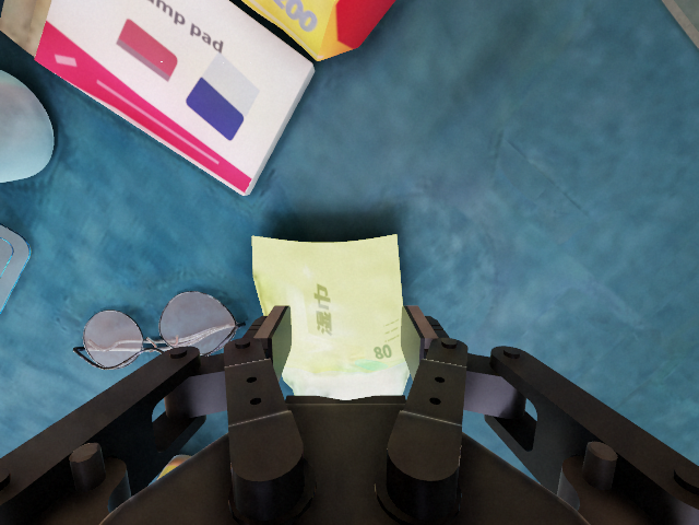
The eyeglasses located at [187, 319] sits 253 mm from the camera.
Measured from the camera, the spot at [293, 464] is 53 mm away.
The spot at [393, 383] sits 269 mm from the camera.
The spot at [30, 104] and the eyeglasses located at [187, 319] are 164 mm apart.
